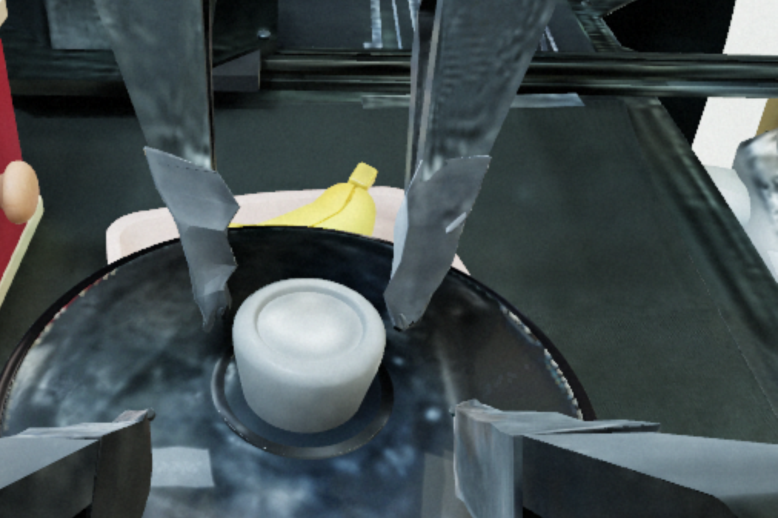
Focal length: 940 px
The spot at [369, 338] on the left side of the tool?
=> No
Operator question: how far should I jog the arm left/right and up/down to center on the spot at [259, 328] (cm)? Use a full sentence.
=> The sideways and vertical offset from the gripper's axis to the spot at [259, 328] is 0.7 centimetres to the left and 0.8 centimetres up.
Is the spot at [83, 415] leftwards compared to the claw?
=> Yes
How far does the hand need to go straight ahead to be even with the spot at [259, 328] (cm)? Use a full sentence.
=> The remaining forward travel before the fingers are even with the spot at [259, 328] is 2.1 centimetres.
